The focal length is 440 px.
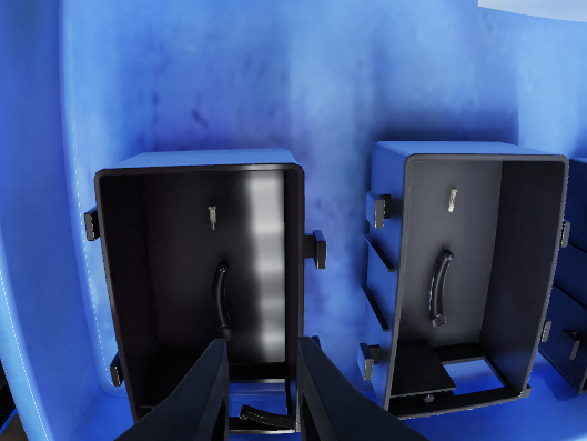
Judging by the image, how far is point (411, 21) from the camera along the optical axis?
0.645ft

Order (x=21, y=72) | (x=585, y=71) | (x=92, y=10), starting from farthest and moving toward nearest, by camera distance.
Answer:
1. (x=585, y=71)
2. (x=92, y=10)
3. (x=21, y=72)

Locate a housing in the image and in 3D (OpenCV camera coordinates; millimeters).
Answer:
(412, 198), at (60, -11, 219)

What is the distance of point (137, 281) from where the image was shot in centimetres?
19.7

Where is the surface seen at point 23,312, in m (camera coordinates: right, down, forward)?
(-0.113, 0.040, 0.160)

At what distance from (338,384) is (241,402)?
181 mm

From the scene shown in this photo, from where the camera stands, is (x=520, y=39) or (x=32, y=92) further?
(x=520, y=39)

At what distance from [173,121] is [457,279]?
0.17 meters

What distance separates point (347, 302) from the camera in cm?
23.4

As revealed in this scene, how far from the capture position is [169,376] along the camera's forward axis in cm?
21.2

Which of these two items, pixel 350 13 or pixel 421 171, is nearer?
pixel 350 13

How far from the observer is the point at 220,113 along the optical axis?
0.20m

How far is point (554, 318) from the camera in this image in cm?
23.3

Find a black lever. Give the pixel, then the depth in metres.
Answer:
[435,314], 0.231 metres

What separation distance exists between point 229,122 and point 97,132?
67mm

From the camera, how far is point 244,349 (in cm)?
23.6

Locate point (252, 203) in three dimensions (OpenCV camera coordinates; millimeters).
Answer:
(-20, -8, 214)

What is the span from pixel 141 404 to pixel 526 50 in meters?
0.27

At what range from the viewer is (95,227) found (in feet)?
0.55
